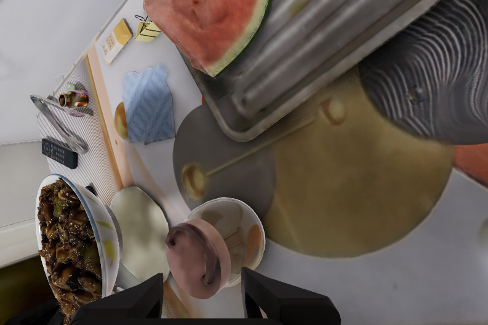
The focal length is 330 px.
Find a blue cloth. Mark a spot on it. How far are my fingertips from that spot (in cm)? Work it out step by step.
Where the fingertips would meet: at (202, 281), depth ~ 18.5 cm
Blue cloth: at (140, 106), depth ~ 60.9 cm
Ahead = object depth - fingertip depth = 60.9 - 18.5 = 42.4 cm
Right of the fingertips ~ -10.8 cm
Down from the fingertips ~ -11.6 cm
Distance = sqrt(ahead**2 + right**2 + down**2) = sqrt(42.4**2 + (-10.8)**2 + (-11.6)**2) = 45.3 cm
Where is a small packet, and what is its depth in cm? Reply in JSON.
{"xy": [111, 47], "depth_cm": 63.7}
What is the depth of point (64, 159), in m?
0.791
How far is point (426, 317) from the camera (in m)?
0.333
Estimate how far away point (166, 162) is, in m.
0.576
